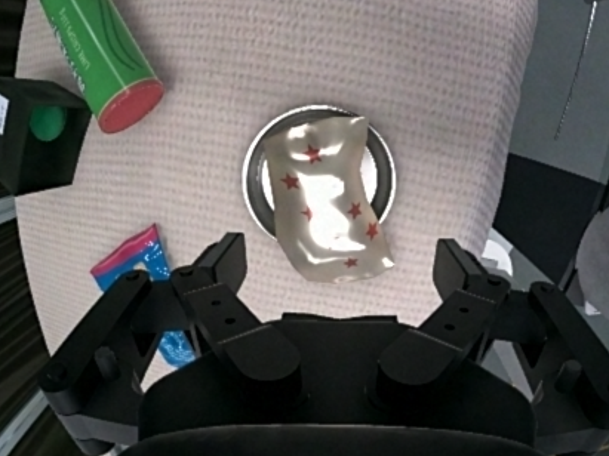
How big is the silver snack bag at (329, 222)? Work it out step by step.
Real size: about 14.9 cm
Edge pixels: (311, 123), (341, 284)
Size in pixels = sqrt((341 - 311)^2 + (284 - 123)^2) = 164 px
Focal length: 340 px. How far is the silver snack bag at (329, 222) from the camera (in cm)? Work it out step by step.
Depth = focal length * real size / size in pixels = 340 * 14.9 / 164 = 30.9 cm
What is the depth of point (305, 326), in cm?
8.1
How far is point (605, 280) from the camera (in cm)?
29.2
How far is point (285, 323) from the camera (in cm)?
8.1
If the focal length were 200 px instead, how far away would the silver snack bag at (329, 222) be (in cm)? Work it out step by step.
Depth = focal length * real size / size in pixels = 200 * 14.9 / 164 = 18.2 cm
